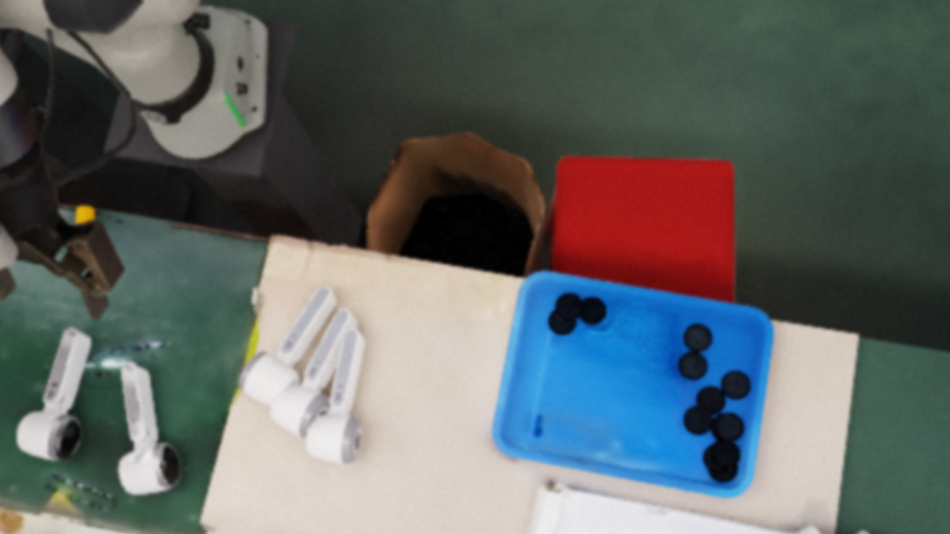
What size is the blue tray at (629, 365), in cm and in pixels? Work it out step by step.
Actual span ≈ 32.7 cm
Edge pixels: (505, 360), (763, 407)
Apparent span = √((763 - 505)² + (407 - 360)²) = 262 px
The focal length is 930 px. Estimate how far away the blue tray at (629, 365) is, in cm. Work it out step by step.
Depth = focal length × actual span / apparent span = 930 × 32.7 / 262 = 116.1 cm
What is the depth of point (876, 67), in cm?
206.3
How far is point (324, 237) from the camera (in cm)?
180.0
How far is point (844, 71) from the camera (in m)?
2.065
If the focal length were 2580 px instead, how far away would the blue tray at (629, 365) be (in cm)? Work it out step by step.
Depth = focal length × actual span / apparent span = 2580 × 32.7 / 262 = 322.0 cm
